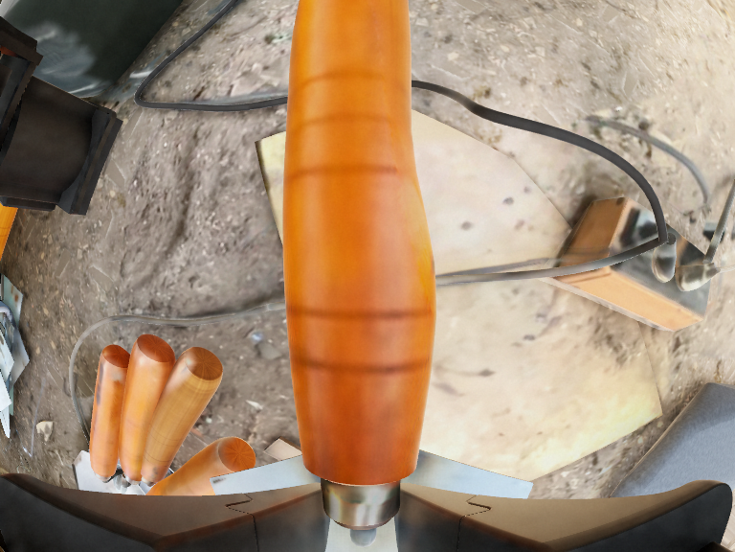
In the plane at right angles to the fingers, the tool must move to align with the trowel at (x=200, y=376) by 4.0 inches to the left and 0.6 inches up.
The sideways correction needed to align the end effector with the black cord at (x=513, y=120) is 2.8 inches to the right.
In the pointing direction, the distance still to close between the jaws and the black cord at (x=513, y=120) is 1.9 inches.
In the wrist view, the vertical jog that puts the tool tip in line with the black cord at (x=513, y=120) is 5.7 inches up.
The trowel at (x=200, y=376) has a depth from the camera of 7.5 inches.
